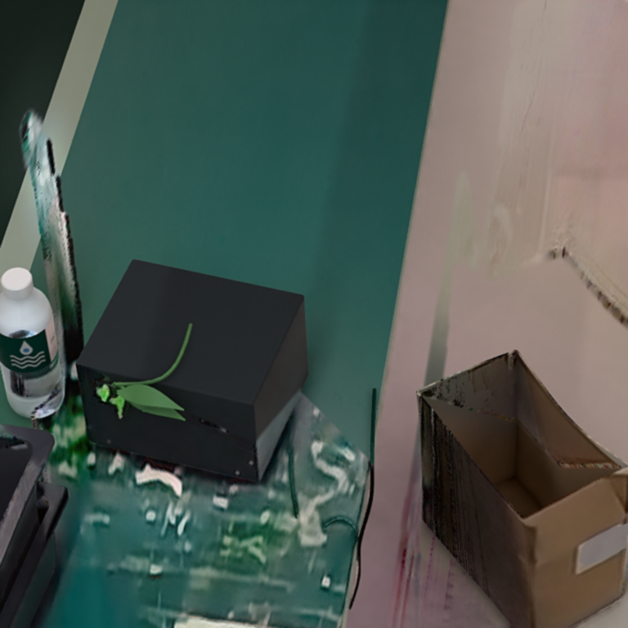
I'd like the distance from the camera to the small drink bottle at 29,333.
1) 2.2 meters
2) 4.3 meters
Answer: 1
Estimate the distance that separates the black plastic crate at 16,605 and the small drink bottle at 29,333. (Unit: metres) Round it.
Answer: 0.3 meters
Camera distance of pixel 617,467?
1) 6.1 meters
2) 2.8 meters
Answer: 2
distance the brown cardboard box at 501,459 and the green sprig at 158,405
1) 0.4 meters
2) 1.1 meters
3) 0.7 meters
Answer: 2
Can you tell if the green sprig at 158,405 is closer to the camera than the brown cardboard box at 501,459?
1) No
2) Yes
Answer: 2
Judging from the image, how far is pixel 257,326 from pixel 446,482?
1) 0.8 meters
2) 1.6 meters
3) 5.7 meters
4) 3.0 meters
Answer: 1
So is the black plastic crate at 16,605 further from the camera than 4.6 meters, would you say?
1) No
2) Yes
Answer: 1
